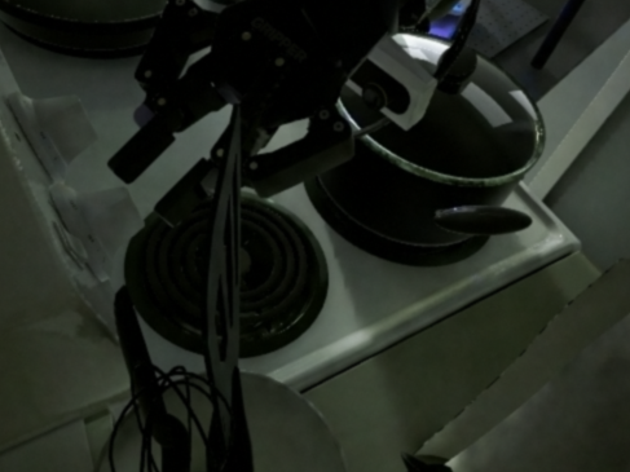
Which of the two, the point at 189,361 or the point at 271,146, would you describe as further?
the point at 271,146

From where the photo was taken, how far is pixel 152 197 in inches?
23.86

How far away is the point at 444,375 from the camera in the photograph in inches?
21.43

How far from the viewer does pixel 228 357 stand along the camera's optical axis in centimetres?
25.1

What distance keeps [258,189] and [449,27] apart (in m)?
0.958

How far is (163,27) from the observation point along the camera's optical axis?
0.329 m

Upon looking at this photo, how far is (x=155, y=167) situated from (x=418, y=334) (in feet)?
1.055

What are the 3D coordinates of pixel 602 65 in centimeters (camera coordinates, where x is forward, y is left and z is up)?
(176.8, -85.9, 51.1)

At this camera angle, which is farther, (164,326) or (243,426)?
(164,326)

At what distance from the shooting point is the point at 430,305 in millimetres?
586

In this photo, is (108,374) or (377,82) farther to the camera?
(377,82)

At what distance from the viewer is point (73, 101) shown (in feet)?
1.090

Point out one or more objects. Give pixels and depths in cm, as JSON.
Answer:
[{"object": "black large pot", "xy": [424, 212], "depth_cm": 57.0}, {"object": "black whisk", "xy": [144, 448], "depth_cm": 19.9}, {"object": "black slotted spatula", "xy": [225, 202], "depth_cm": 22.2}]

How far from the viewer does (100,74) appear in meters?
0.699

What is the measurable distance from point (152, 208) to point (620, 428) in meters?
0.468

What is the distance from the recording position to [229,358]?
255 millimetres

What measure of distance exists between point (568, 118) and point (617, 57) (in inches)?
9.73

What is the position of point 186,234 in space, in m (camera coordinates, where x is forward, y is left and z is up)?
(0.572, 0.123, 0.001)
